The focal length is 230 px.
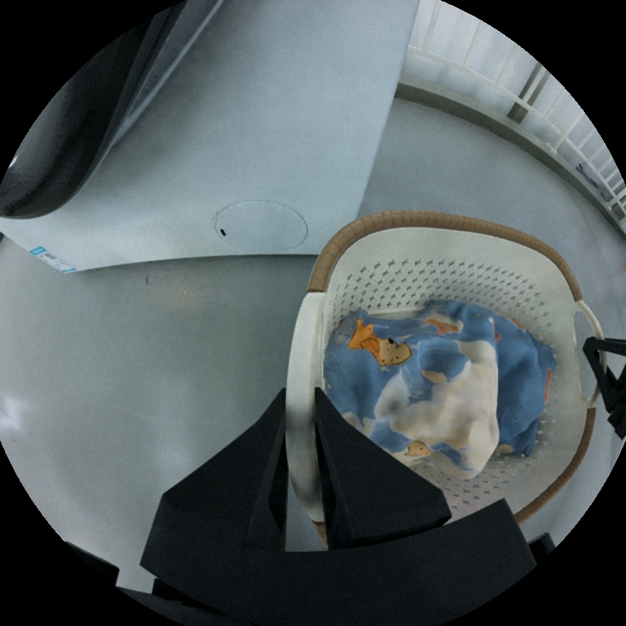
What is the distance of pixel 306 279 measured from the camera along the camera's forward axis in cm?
34.2

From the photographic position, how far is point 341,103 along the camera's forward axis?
11.0 centimetres

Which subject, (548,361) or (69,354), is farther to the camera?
(69,354)

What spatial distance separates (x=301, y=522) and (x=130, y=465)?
0.936 ft

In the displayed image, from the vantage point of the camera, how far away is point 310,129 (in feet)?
0.431

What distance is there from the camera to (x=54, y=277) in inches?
12.85

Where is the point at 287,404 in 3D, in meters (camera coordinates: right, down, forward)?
(-0.009, 0.034, 0.081)

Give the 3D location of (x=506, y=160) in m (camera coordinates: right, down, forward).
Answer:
(0.755, -0.593, 0.542)

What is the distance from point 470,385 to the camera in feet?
0.445

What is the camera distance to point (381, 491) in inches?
1.35

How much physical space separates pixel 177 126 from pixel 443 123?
36.91 inches

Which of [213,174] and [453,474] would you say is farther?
[213,174]

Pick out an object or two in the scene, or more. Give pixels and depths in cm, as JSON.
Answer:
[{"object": "blue clothes", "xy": [532, 376], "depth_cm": 14.1}]

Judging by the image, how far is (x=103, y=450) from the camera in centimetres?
23.7

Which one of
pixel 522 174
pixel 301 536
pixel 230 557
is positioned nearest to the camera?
pixel 230 557

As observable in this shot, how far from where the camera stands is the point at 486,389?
13.1 centimetres

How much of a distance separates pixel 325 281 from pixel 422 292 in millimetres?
167

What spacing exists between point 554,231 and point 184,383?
3.563 ft
